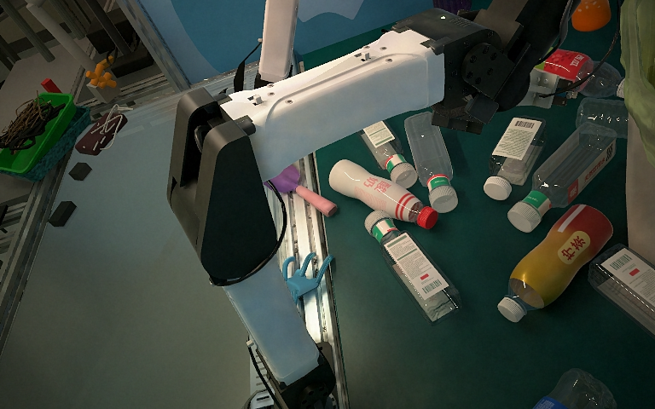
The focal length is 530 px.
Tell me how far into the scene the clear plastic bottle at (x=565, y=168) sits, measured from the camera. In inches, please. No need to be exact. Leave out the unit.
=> 30
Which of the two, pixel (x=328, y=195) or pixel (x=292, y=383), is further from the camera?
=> pixel (x=328, y=195)
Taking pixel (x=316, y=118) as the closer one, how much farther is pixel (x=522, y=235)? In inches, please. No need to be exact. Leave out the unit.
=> 14
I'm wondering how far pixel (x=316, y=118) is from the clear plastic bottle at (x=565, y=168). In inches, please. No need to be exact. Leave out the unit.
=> 19
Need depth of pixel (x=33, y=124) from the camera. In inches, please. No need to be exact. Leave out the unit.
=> 51
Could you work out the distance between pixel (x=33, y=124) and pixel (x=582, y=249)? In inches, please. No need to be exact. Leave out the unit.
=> 48
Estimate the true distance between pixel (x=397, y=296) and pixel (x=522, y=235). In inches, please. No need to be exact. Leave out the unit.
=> 8
